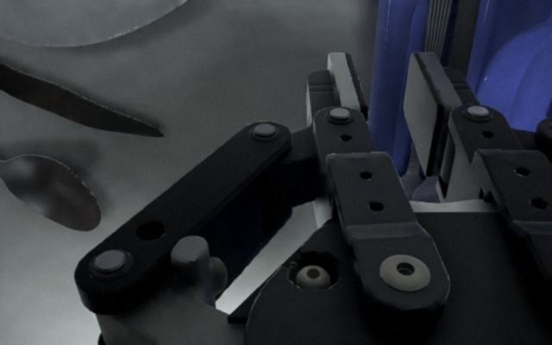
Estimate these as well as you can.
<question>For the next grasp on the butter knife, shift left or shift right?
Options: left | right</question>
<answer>left</answer>
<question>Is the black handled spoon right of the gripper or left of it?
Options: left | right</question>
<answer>left</answer>
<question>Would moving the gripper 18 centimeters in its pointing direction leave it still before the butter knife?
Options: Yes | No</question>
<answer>No</answer>
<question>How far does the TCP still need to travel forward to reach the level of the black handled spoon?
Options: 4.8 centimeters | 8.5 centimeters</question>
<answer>8.5 centimeters</answer>
